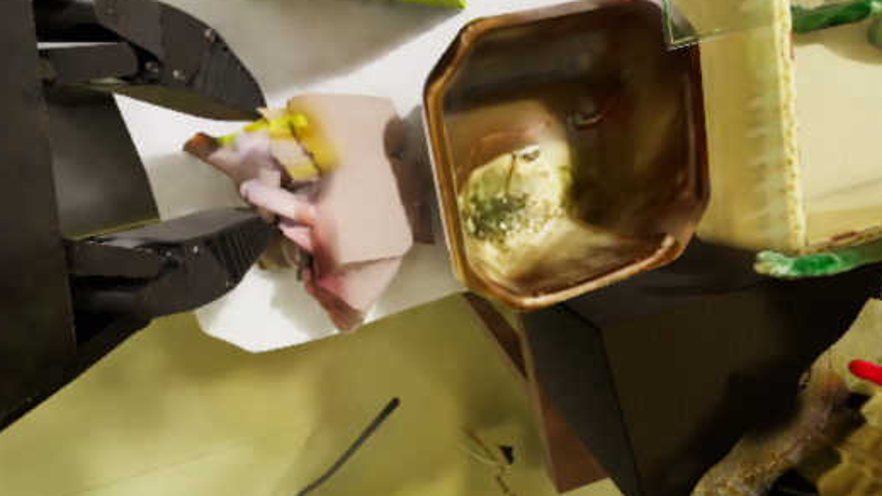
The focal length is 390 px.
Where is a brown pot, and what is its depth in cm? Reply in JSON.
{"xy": [527, 206], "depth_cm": 22.8}
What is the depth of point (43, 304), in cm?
6.6
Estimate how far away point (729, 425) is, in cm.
22.4
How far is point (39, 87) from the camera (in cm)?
6.4
